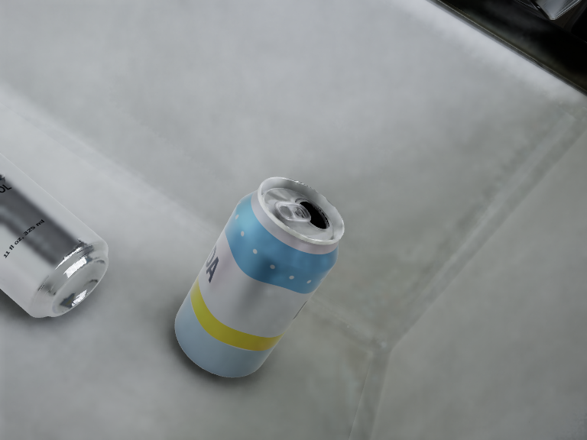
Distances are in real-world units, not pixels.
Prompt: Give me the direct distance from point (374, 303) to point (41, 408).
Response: about 25.2 centimetres

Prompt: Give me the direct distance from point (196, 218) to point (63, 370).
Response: about 17.8 centimetres

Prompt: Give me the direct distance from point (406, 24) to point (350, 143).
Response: about 9.0 centimetres

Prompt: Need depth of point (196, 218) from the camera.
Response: about 45.3 centimetres

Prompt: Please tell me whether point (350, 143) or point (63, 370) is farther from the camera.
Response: point (350, 143)

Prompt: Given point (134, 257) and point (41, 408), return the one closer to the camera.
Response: point (41, 408)

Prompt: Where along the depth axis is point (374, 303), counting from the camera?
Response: about 43.8 centimetres

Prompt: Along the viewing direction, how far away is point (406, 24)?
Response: about 36.5 centimetres

